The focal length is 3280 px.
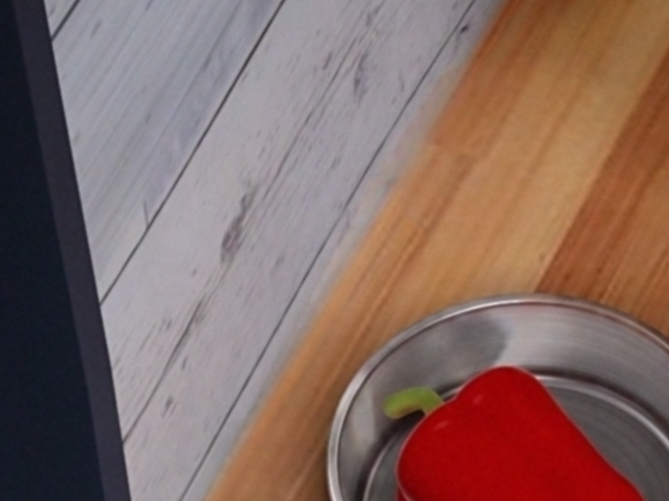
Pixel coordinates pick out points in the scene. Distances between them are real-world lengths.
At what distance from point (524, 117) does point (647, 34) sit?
45 millimetres

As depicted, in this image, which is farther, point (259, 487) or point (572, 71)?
point (572, 71)

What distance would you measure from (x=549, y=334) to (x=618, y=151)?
77 mm

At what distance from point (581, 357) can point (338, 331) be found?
0.07 m

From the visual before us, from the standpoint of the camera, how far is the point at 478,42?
914mm

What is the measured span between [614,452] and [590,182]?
0.09 metres

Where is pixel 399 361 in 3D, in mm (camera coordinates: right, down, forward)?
(16, 28, 821)

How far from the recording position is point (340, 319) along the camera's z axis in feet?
2.82

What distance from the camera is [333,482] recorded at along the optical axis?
2.602 feet

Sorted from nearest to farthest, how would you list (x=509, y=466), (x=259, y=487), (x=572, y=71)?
(x=509, y=466), (x=259, y=487), (x=572, y=71)

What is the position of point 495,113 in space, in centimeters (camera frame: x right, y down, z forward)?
(4.4, -3.8, 89.8)

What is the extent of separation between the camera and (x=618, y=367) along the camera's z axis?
2.726ft

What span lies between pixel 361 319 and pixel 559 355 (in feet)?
0.18

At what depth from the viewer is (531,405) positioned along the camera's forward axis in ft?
2.57

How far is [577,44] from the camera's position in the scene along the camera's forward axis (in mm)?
911

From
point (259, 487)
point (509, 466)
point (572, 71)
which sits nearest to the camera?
point (509, 466)

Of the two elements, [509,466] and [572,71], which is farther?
[572,71]

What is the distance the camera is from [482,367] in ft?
2.76

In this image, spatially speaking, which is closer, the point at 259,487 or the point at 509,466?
the point at 509,466

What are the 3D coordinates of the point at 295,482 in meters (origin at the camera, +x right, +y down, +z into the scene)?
(-0.010, 0.059, 0.828)

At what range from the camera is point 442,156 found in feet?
2.92

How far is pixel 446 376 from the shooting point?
0.84m
